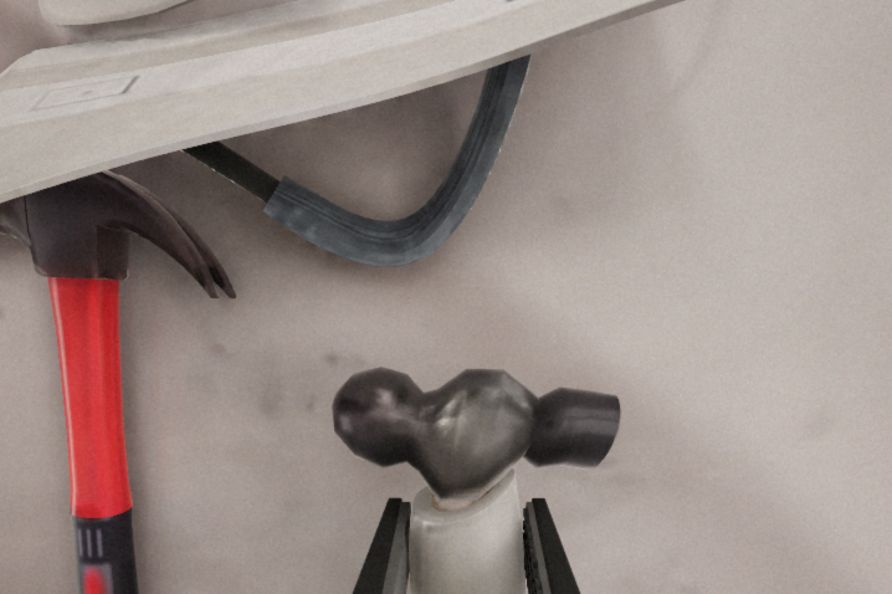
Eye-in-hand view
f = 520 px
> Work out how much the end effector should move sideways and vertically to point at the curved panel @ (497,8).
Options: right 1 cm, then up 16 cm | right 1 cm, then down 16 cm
right 1 cm, then up 16 cm
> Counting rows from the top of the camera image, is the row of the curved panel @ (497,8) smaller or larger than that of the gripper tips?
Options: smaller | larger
smaller
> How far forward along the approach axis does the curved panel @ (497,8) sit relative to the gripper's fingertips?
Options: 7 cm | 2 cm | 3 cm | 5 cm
3 cm
